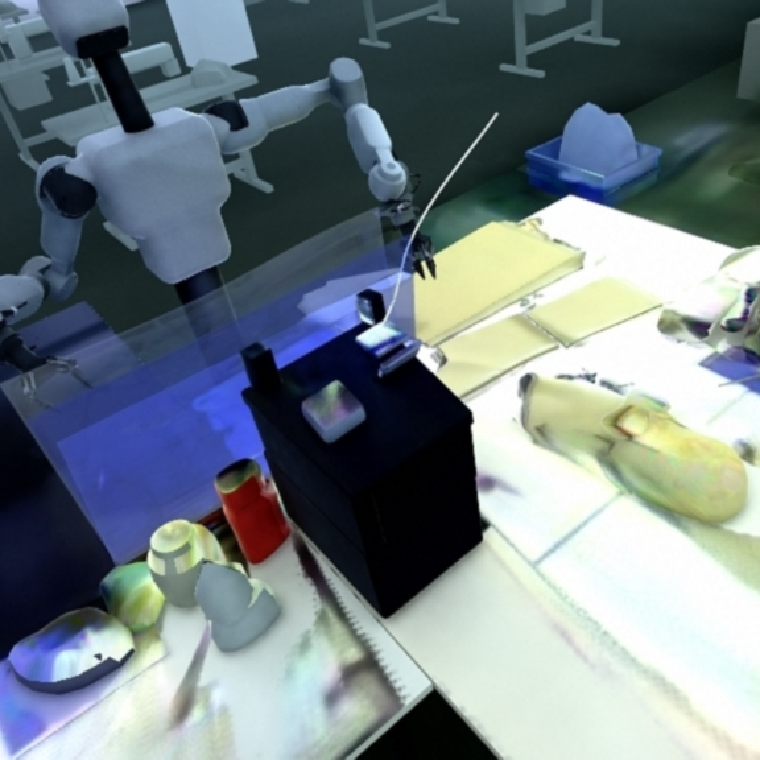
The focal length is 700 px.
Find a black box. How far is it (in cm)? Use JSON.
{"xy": [388, 512], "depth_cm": 114.5}
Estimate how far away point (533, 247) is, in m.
2.24
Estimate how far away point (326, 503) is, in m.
1.20
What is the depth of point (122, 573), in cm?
141.8
